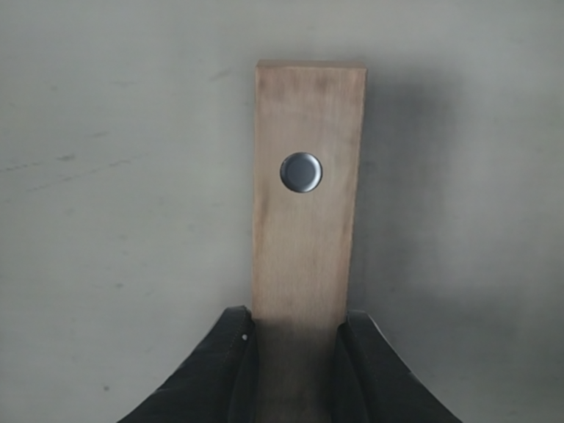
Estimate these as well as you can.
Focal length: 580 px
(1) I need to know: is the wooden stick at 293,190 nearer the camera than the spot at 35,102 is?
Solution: yes
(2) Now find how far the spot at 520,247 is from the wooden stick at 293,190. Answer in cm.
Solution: 6.6 cm
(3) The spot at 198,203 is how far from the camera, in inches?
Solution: 5.3 in
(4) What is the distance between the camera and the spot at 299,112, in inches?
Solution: 3.7 in
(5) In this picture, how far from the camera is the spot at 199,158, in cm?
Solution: 13.0 cm
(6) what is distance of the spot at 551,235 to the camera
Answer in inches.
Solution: 5.3 in
